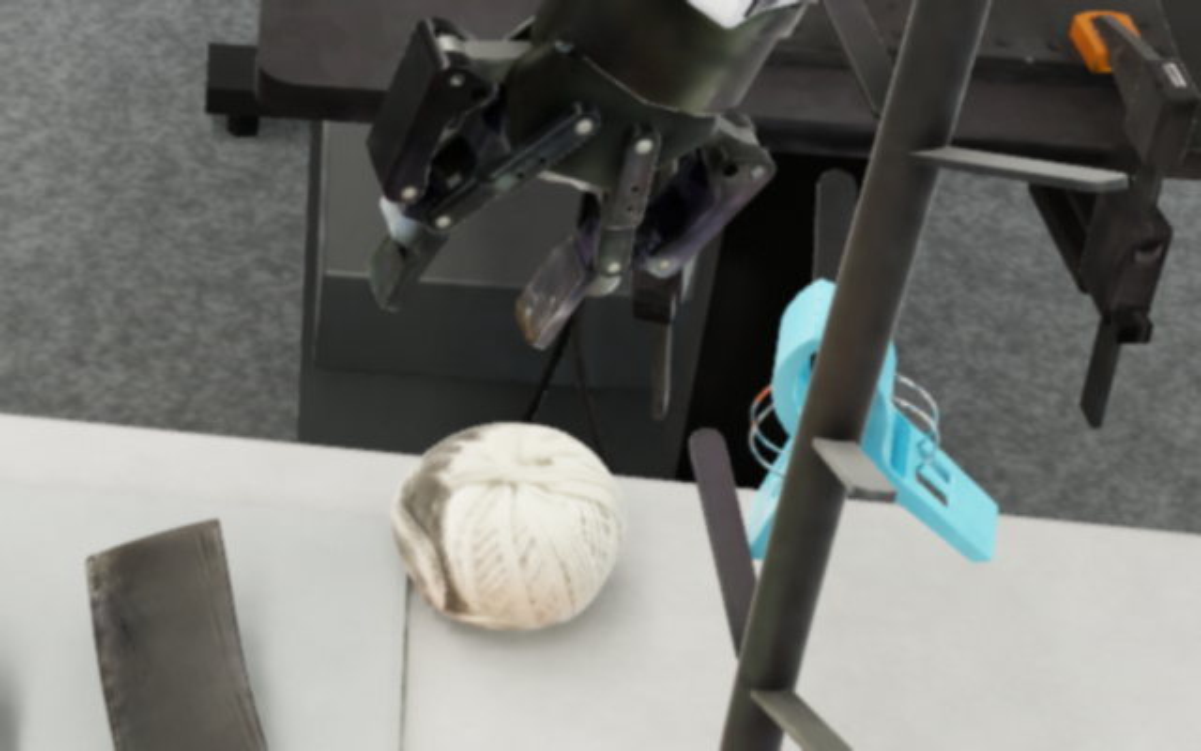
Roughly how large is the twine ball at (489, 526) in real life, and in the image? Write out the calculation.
Actual size ~ 9.4 cm
Edge pixels: (392, 526), (626, 526)
Apparent size = 626 - 392 = 234 px
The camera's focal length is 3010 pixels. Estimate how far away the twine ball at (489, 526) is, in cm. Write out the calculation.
Distance from the camera = focal length * actual size / apparent size = 3010 * 9.4 / 234 = 120.9 cm
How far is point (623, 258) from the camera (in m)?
1.046
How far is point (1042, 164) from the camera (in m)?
0.761
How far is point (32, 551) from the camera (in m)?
1.171
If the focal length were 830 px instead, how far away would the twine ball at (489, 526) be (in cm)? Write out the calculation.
Distance from the camera = focal length * actual size / apparent size = 830 * 9.4 / 234 = 33.3 cm
